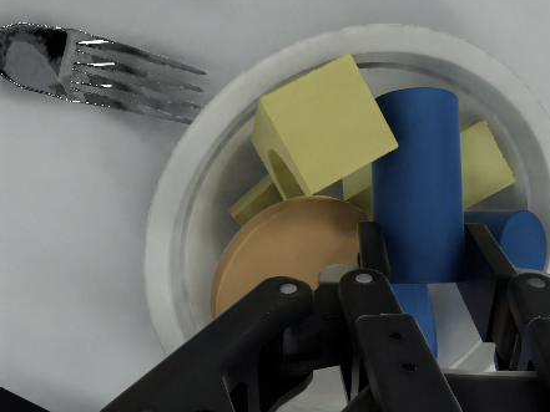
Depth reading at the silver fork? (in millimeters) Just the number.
176
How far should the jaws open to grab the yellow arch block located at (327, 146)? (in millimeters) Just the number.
30
